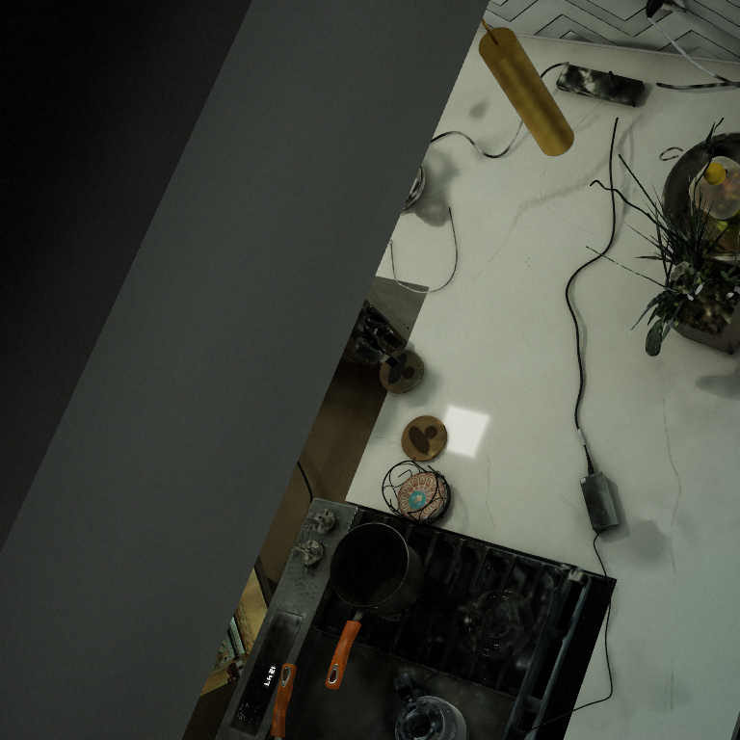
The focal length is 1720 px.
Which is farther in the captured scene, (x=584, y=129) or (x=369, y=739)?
(x=584, y=129)

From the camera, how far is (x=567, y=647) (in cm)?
324.9

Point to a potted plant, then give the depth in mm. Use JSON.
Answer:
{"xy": [716, 282], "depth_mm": 3274}

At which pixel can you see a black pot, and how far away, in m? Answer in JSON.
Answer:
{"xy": [357, 560], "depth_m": 3.459}

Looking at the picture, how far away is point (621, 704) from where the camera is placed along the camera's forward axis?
3185mm

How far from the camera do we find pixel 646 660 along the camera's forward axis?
3.199 meters

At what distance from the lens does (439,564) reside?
3.471 m

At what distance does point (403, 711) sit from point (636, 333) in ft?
2.920

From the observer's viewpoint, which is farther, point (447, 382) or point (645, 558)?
point (447, 382)

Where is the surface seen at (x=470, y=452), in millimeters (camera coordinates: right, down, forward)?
(205, 168, 3518)

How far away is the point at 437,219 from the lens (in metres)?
3.776

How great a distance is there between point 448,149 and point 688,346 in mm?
764

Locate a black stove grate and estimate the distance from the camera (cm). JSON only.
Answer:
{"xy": [502, 585], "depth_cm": 334.1}

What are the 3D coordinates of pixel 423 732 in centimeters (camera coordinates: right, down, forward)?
(9.9, 67.3, 320.0)

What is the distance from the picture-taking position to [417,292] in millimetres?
3719

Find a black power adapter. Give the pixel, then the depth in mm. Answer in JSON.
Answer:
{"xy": [594, 496], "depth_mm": 3333}

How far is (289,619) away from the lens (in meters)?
3.542

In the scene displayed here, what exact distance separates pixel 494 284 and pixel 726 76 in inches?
25.70

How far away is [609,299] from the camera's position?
3527 mm

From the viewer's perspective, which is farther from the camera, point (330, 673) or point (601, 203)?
point (601, 203)

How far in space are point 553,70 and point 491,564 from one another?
1.128 metres
